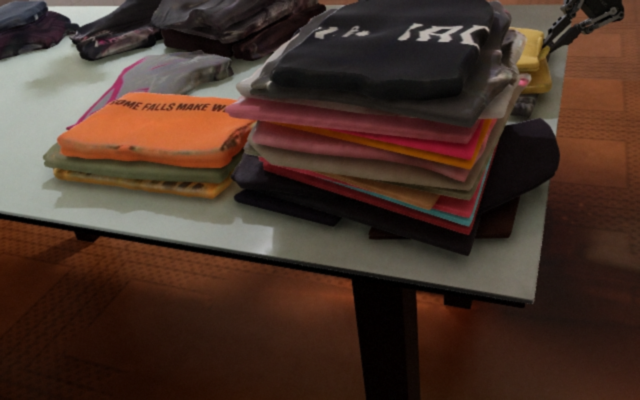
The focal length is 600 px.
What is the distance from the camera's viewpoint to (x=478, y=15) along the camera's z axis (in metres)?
0.649

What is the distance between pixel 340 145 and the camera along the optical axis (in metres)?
0.619

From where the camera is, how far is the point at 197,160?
2.521 feet

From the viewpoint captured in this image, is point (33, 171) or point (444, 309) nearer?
point (33, 171)

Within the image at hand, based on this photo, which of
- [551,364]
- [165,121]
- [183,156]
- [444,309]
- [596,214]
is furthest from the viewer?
[596,214]

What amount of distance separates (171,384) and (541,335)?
0.920m

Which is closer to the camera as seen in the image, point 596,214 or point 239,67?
point 239,67

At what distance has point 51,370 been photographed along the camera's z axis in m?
1.563

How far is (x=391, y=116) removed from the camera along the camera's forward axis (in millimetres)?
583

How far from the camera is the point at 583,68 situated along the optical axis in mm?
2662

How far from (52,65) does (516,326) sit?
1.252 meters

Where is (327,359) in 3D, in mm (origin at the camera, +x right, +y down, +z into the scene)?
(19, 396, 1482)

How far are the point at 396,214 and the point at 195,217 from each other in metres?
0.257

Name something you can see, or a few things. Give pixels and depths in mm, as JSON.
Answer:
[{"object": "folded garment", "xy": [403, 172], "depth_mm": 587}, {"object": "dark red shirt", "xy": [380, 202], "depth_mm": 644}]

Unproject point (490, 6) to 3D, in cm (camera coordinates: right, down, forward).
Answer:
(19.5, -22.1, 68.0)

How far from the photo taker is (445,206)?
0.589 m

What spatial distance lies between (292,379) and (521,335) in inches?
22.56

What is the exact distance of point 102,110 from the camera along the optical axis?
89.2cm
